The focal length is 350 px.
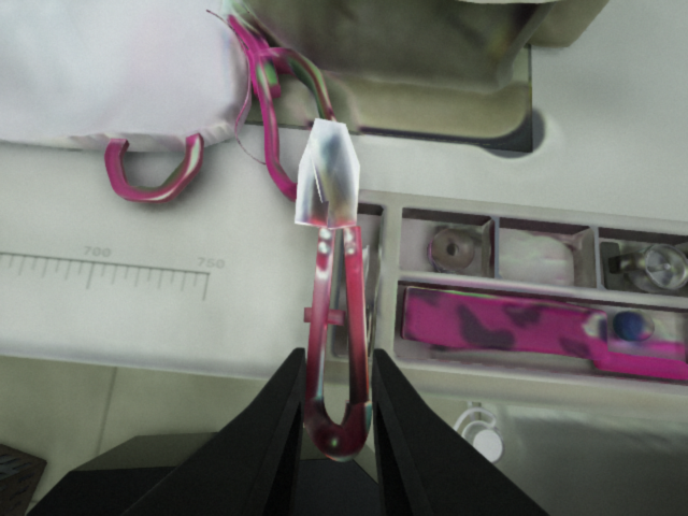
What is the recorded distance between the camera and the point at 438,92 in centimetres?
17.5

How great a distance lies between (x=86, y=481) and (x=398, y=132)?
0.766m

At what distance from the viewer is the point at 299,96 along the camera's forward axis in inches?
6.80

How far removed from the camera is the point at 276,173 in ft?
0.484

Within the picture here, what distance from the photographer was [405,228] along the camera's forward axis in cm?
17.6

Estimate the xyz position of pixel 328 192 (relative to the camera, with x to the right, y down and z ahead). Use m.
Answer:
(-0.005, -0.022, 0.120)

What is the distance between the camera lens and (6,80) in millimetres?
166

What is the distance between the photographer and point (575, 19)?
0.162 meters

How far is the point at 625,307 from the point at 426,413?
0.158 metres

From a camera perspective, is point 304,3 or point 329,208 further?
point 304,3

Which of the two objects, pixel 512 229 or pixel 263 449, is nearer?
pixel 263 449

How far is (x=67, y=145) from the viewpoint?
161 millimetres

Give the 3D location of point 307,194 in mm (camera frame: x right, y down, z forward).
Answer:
(-12, -22, 121)

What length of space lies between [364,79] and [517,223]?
0.337 feet

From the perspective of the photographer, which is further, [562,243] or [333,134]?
[562,243]

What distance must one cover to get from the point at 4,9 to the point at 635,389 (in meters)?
0.337

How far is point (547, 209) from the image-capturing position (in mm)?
164
